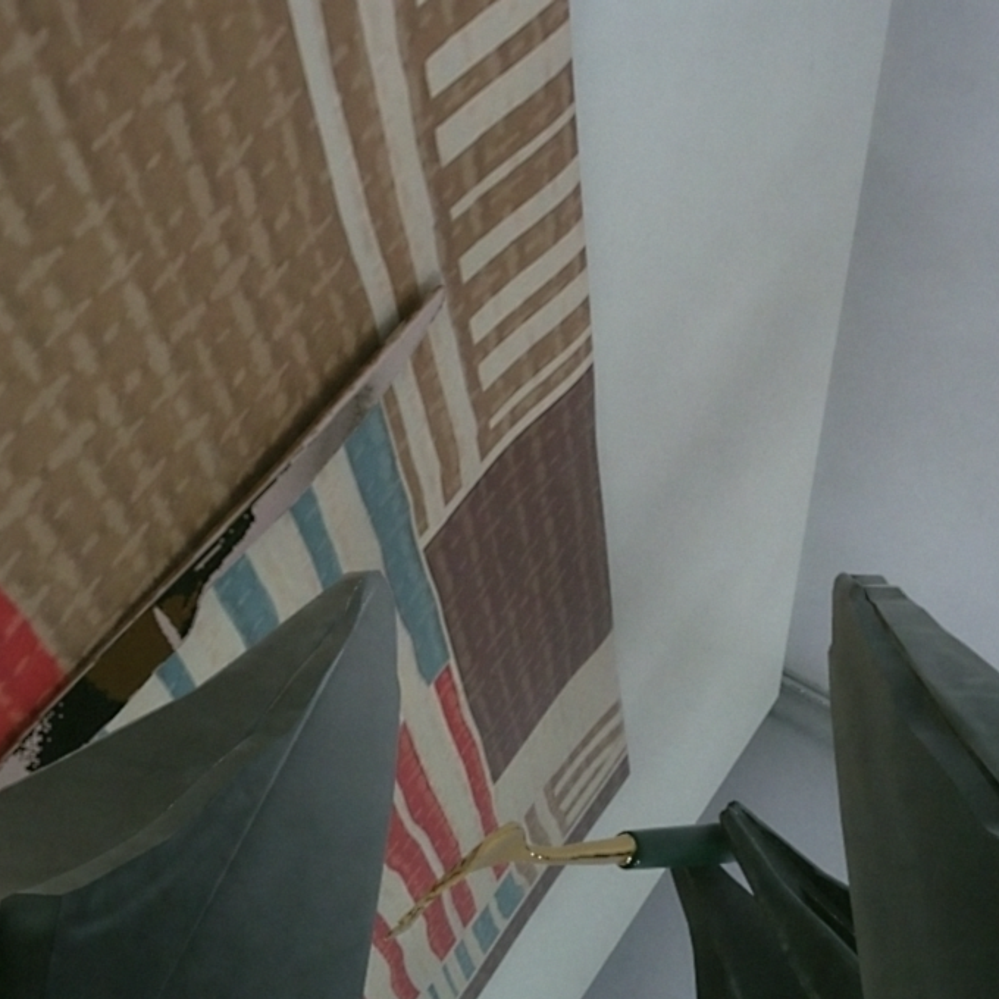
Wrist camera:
**Question:** Given the gripper's current pointing direction, how far ahead of the fingertips is the knife seen at (178, 608) in millimetres? Tell me briefly.
**Answer:** Around 110 millimetres to go.

**Question:** Is the point at (59, 488) left or right of the gripper, and by how much in millimetres? Tell me briefly.
**Answer:** From here, 105 millimetres left.

**Question:** How far forward is the utensil seen at (694, 852), measured from the fingertips along where the gripper points in millimetres? Tell me briefly.
**Answer:** Approx. 122 millimetres.

**Question:** How far must the jaws travel forward to reach the level of the point at (429, 470) in millimetres? Tell me briefly.
**Answer:** 193 millimetres.

